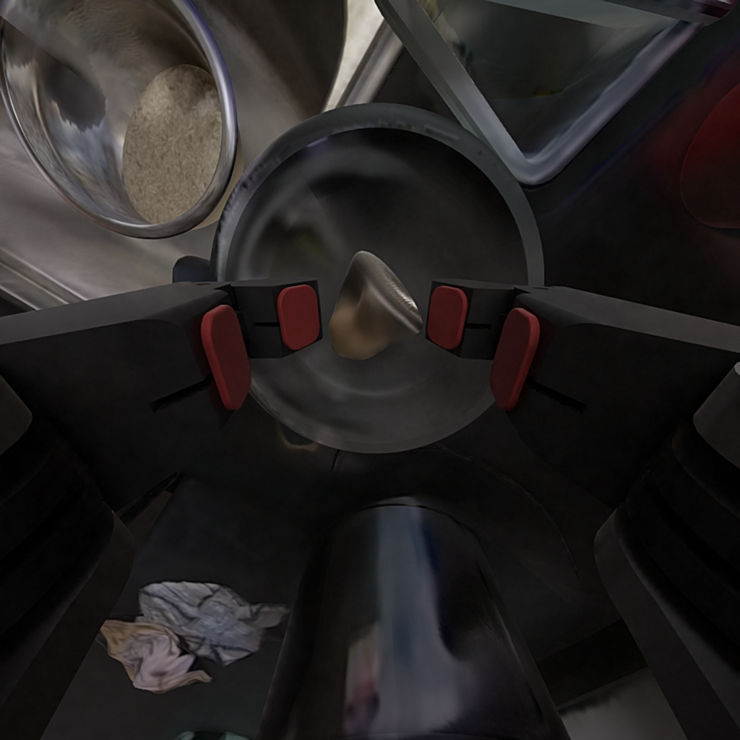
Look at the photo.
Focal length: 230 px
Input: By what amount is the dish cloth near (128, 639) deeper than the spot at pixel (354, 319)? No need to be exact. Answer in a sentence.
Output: The dish cloth near (128, 639) is 8 inches farther back.
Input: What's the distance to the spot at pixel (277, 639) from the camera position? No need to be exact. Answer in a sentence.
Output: The depth is 14 inches.
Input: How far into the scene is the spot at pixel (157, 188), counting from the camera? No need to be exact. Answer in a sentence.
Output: It's about 11 inches away.
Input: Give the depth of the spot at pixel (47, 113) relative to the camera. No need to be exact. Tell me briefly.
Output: Somewhere near 9 inches.
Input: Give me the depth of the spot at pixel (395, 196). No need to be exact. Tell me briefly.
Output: 6 inches from the camera.
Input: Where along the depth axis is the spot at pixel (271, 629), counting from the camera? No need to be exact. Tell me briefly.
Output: Somewhere near 13 inches.
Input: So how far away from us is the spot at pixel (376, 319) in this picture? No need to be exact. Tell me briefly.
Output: 5 inches from the camera.
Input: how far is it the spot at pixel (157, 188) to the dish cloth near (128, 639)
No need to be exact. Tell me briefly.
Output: About 25 inches.
